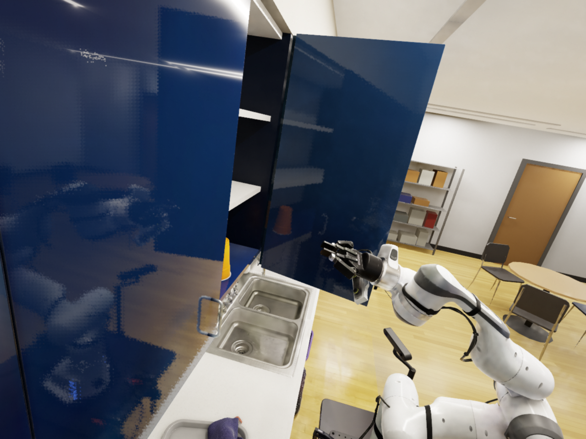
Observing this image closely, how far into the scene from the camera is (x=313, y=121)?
930mm

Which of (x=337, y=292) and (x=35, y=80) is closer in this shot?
(x=35, y=80)

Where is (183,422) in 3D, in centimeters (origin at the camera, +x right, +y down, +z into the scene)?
(-41.2, 76.3, 106.7)

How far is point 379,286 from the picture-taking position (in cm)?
81.1

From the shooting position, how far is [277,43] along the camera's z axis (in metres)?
0.907

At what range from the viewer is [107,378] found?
359 millimetres

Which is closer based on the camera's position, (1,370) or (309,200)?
(1,370)

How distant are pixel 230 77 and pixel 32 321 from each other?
1.460ft

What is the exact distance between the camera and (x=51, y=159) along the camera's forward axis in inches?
9.01

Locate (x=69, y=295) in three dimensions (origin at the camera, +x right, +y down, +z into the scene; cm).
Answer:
(-21.7, 7.4, 27.5)

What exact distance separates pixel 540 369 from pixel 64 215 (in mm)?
988

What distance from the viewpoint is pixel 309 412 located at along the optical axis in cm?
210.6

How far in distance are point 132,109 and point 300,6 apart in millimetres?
865

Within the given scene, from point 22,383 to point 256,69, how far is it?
3.122ft

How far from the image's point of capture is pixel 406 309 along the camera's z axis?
738 millimetres

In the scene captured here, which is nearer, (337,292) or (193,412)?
(337,292)

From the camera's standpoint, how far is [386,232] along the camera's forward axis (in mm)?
924

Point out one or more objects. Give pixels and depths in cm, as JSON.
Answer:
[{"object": "cupboard door", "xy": [344, 110], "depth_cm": 88.6}]
